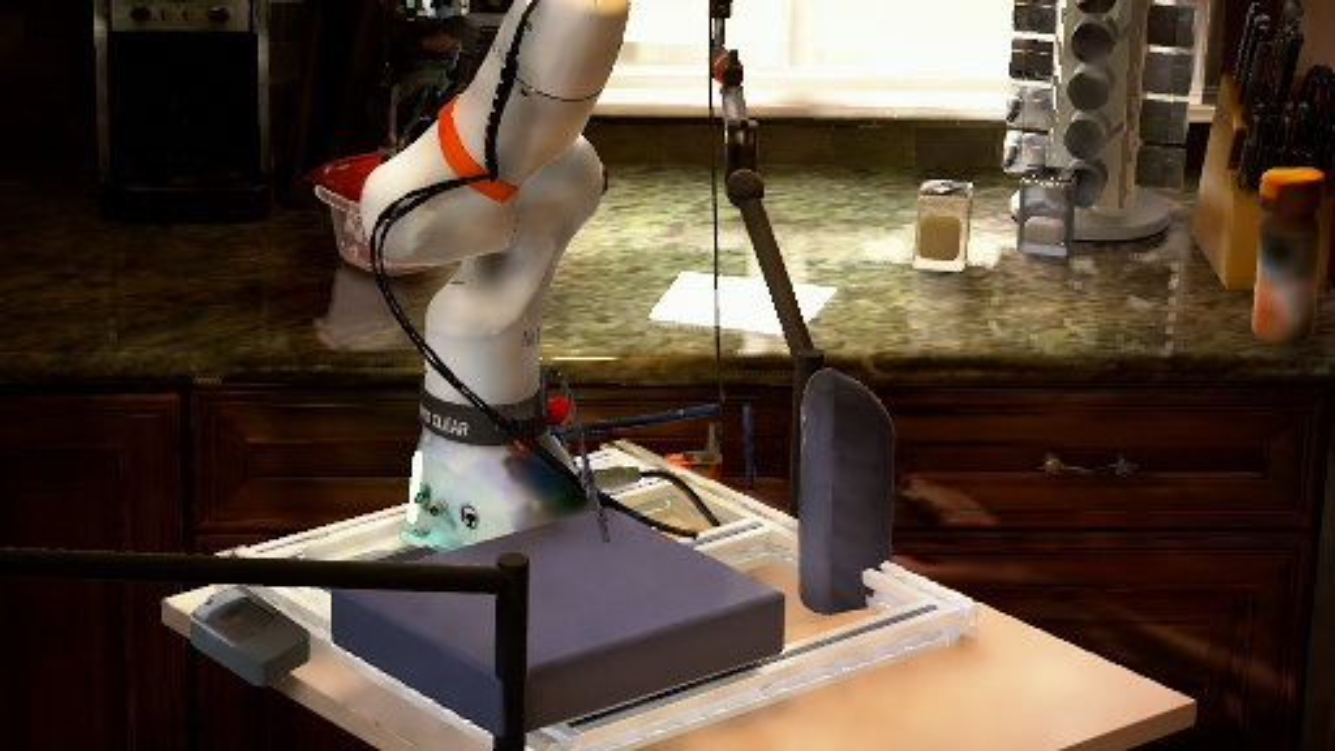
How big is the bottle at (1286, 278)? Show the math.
Real span ≈ 18.8 cm
Endpoints: (1283, 344), (1293, 167)
Span in pixels = √((1293 - 1283)² + (344 - 167)²) = 177 px
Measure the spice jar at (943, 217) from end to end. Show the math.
Real span ≈ 10.1 cm
Endpoints: (939, 271), (947, 180)
Span in pixels = √((947 - 939)² + (271 - 180)²) = 91 px
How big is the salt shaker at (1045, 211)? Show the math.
Real span ≈ 9.8 cm
Endpoints: (1044, 254), (1048, 167)
Span in pixels = √((1048 - 1044)² + (254 - 167)²) = 87 px
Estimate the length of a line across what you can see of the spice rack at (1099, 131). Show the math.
Real span ≈ 20.6 cm
Endpoints: (1006, 115), (1188, 126)
Span in pixels = √((1188 - 1006)² + (126 - 115)²) = 182 px
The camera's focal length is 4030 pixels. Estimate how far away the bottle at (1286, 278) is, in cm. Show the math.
Distance from the camera = focal length · real span / span in pixels = 4030 · 18.8 / 177 = 428.0 cm
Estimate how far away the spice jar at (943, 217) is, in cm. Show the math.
Distance from the camera = focal length · real span / span in pixels = 4030 · 10.1 / 91 = 447.3 cm
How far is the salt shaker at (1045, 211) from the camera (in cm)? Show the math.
Distance from the camera = focal length · real span / span in pixels = 4030 · 9.8 / 87 = 454.0 cm
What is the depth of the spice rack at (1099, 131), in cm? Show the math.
Distance from the camera = focal length · real span / span in pixels = 4030 · 20.6 / 182 = 456.1 cm
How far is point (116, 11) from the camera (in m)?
4.406
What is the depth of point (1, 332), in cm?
416.4
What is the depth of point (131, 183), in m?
4.495
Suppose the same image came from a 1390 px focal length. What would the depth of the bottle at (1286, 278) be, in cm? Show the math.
Distance from the camera = focal length · real span / span in pixels = 1390 · 18.8 / 177 = 147.6 cm
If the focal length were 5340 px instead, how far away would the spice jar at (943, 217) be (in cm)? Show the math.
Distance from the camera = focal length · real span / span in pixels = 5340 · 10.1 / 91 = 592.7 cm
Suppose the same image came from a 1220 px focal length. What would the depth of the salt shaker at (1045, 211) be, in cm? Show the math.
Distance from the camera = focal length · real span / span in pixels = 1220 · 9.8 / 87 = 137.4 cm
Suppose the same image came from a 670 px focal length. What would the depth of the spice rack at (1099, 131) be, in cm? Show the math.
Distance from the camera = focal length · real span / span in pixels = 670 · 20.6 / 182 = 75.8 cm
